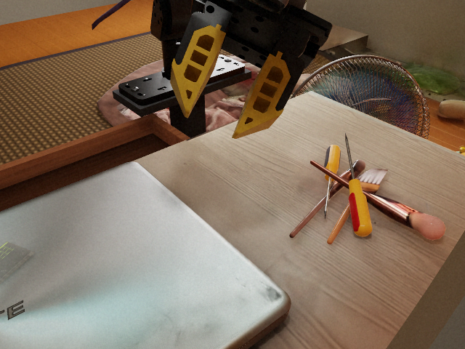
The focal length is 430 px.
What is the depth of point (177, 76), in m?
0.299
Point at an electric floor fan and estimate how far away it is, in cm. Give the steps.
Position in the image: (362, 86)
Endpoints: (314, 71), (427, 105)
Apparent span = sqrt((427 - 314)^2 + (105 - 71)^2) = 118 px
Physical span: about 28.6 cm
Distance = focal length * physical span / apparent span = 430 * 28.6 / 118 = 104.2 cm
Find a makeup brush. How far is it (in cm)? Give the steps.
Position in the image: (405, 214)
Endpoints: (399, 223), (406, 205)
Apparent span = sqrt((406 - 399)^2 + (223 - 205)^2) = 19 px
Physical span: about 1.8 cm
Distance = focal length * physical span / apparent span = 430 * 1.8 / 19 = 40.7 cm
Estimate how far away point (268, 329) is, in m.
0.302
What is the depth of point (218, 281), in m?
0.324
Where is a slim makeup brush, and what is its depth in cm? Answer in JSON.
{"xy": [312, 214], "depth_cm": 41.1}
